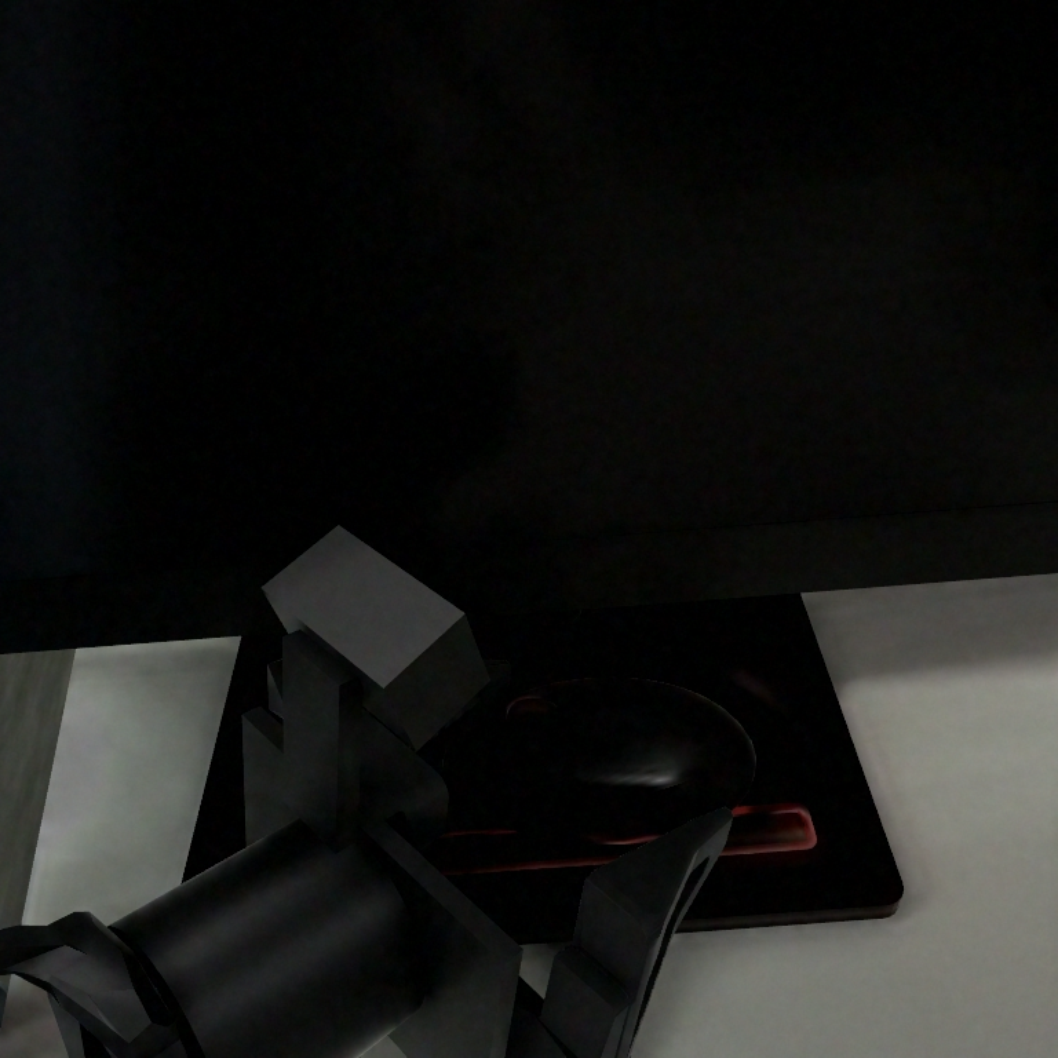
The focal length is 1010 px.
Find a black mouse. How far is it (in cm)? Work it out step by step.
Pixel: (682, 740)
Edges: (442, 760), (756, 760)
Apparent size = 756 - 442 = 314 px
Real size ≈ 10.6 cm
Distance = focal length × real size / apparent size = 1010 × 10.6 / 314 = 34.1 cm
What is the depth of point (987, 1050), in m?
0.28
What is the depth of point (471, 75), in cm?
21.0
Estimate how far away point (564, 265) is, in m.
0.23
